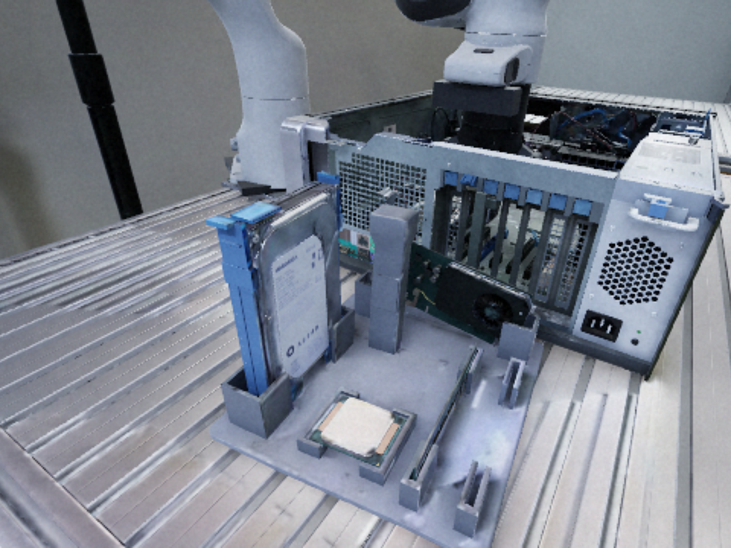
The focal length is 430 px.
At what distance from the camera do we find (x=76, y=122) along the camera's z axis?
3.613 feet

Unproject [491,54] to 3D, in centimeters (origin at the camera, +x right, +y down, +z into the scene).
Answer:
(12.7, -22.2, 42.5)

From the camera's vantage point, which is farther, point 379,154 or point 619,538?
point 379,154

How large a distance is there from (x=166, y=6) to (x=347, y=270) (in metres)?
1.083

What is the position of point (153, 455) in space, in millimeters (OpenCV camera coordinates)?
(-148, 128, 315)

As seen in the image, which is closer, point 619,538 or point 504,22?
point 619,538

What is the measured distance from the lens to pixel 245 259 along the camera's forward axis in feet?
0.852

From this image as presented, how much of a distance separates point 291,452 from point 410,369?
0.123 meters

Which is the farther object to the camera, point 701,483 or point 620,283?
point 620,283

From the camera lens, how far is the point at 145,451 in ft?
1.043

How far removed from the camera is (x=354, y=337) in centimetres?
41.7

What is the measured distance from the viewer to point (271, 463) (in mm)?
300

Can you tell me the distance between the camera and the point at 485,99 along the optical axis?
0.434 m

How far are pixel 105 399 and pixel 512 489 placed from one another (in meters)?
0.320

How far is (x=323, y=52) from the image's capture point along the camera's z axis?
170.2 centimetres

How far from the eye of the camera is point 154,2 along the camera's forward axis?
1161 mm

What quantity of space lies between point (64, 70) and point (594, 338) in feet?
4.078
